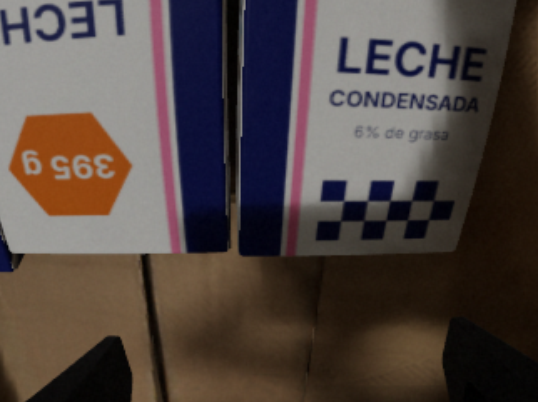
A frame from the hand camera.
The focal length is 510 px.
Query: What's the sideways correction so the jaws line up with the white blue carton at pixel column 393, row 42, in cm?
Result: right by 2 centimeters
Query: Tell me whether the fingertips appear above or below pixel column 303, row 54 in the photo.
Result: below
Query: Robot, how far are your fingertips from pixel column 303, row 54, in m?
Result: ~0.06 meters
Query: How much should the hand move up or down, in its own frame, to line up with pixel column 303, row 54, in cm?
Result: up by 6 centimeters
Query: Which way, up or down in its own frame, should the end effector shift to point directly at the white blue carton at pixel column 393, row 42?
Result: up
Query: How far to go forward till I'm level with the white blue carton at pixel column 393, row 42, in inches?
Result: ~1 inch
